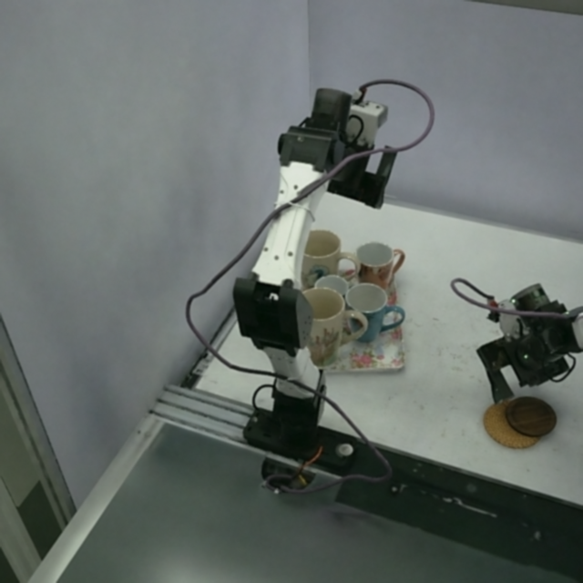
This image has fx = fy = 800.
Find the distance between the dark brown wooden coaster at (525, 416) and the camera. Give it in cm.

145 centimeters

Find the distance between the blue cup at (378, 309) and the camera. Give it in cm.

154 centimeters

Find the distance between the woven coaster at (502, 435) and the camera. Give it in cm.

143 centimeters

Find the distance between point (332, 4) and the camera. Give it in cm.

174 centimeters

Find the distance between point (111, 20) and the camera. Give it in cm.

111 centimeters

